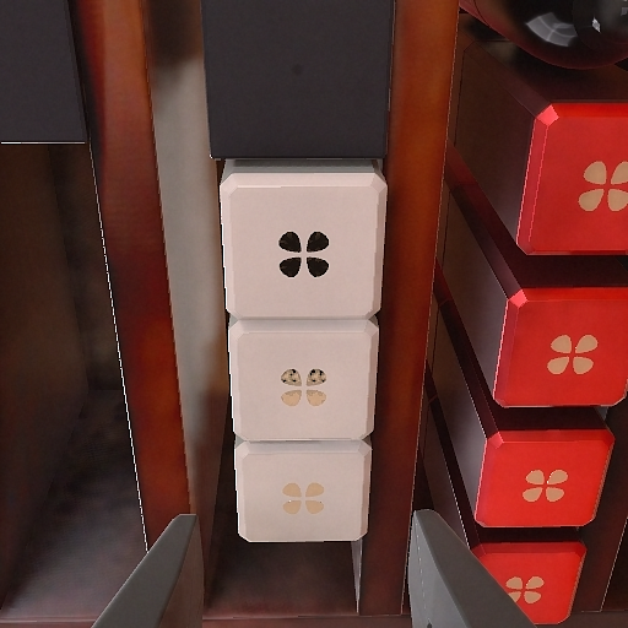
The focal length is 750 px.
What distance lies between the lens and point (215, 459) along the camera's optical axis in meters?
0.167

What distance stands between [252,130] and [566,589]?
0.096 meters

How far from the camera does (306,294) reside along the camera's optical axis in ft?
0.335

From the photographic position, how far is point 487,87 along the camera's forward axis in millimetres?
115

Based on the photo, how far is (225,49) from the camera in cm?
8.9

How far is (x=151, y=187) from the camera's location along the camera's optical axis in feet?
0.325

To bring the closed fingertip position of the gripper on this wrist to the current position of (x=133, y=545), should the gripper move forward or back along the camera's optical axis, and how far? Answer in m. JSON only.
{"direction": "forward", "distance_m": 0.046}

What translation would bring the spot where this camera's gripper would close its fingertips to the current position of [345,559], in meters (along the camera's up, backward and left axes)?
(-0.016, -0.043, -0.007)

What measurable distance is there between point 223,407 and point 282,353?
0.085 m

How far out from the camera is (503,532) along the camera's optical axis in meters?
0.130

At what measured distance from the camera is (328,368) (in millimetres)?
108

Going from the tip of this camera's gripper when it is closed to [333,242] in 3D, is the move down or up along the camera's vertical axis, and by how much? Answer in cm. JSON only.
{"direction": "up", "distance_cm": 4.3}

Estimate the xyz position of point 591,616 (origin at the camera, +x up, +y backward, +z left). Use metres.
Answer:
(-0.057, -0.143, -0.053)

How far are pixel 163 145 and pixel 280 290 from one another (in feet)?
0.083

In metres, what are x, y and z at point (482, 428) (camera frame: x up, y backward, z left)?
(-0.018, -0.119, -0.027)

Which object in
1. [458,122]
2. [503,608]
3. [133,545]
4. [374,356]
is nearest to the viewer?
[503,608]

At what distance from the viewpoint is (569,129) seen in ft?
0.302

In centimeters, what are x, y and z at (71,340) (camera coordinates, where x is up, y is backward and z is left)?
(-0.7, -18.8, 6.1)

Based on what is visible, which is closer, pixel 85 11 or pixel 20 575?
pixel 85 11

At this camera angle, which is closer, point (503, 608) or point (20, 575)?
point (503, 608)

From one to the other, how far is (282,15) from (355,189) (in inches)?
0.88

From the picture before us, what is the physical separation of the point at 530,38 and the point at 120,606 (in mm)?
88

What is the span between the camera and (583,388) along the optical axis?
11.1 centimetres

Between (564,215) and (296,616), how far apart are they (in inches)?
3.52

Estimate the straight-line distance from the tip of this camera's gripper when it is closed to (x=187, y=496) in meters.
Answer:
0.026

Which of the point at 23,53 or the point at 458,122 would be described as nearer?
the point at 23,53

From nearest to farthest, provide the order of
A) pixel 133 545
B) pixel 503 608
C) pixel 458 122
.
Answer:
pixel 503 608 < pixel 458 122 < pixel 133 545
